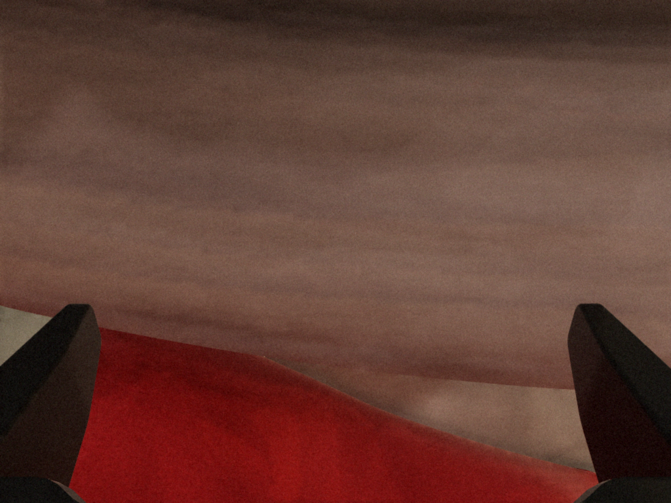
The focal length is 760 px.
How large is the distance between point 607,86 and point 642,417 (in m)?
0.119

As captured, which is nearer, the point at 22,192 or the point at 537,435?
the point at 22,192

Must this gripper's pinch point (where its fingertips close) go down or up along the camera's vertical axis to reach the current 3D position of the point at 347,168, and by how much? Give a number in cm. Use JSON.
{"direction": "up", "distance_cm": 3.7}

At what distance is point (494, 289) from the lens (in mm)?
224

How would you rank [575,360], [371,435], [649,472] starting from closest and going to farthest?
[649,472] < [575,360] < [371,435]

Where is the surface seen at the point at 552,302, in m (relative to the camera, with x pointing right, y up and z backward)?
(0.063, -0.015, -0.222)

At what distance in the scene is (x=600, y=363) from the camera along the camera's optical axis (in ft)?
0.408

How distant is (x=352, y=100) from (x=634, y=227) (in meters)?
0.086

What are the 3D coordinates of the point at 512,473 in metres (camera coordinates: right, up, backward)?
(0.113, -0.142, -0.488)

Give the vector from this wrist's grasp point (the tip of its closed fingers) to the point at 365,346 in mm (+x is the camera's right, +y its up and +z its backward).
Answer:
(10, -19, -115)

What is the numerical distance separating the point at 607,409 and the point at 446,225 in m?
0.102

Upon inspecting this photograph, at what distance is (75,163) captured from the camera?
225mm

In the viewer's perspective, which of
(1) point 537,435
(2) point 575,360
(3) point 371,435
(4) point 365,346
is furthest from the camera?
(1) point 537,435

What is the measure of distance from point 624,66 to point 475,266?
0.221 feet

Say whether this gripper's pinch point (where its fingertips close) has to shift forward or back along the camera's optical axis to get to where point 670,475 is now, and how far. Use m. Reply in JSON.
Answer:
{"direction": "back", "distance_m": 0.035}

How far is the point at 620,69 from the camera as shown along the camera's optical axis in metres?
0.205

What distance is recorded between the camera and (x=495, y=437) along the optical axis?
593 mm

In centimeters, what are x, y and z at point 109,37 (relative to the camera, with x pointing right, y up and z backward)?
(-6.5, 6.1, -21.9)

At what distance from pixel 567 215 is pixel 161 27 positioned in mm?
127

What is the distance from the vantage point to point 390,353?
25.7 centimetres

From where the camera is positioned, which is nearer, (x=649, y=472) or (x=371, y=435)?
(x=649, y=472)

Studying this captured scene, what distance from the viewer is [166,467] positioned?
0.391m

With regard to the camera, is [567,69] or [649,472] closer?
[649,472]

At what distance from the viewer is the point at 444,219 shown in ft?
0.718

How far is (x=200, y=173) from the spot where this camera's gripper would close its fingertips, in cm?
10.0

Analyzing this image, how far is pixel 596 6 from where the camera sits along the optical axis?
0.687 ft

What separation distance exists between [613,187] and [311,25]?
3.76 inches
